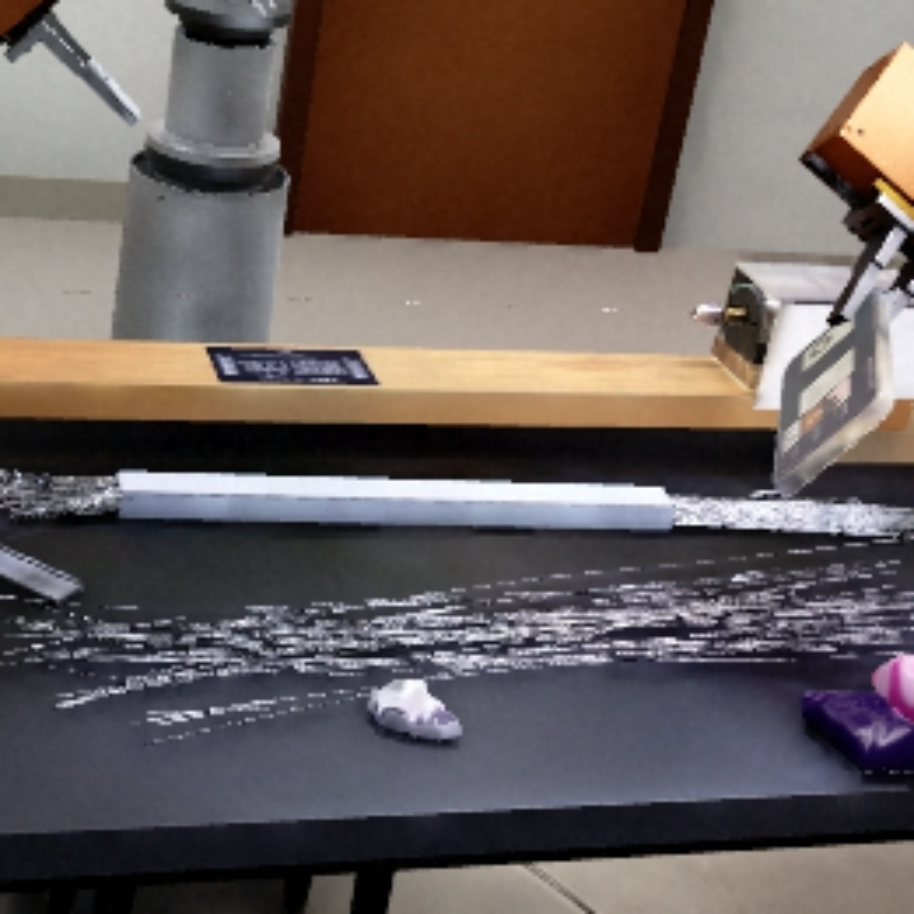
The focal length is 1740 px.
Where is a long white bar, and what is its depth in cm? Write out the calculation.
Pixel: (425, 499)
Endpoints: (119, 494), (675, 510)
Size in pixels = √((675 - 119)² + (510 - 494)²) = 556 px
Real size ≈ 33.1 cm
Distance = focal length · real size / size in pixels = 1740 · 33.1 / 556 = 103.6 cm
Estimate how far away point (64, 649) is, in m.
0.844
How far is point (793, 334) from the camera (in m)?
1.120
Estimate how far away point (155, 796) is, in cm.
75.0
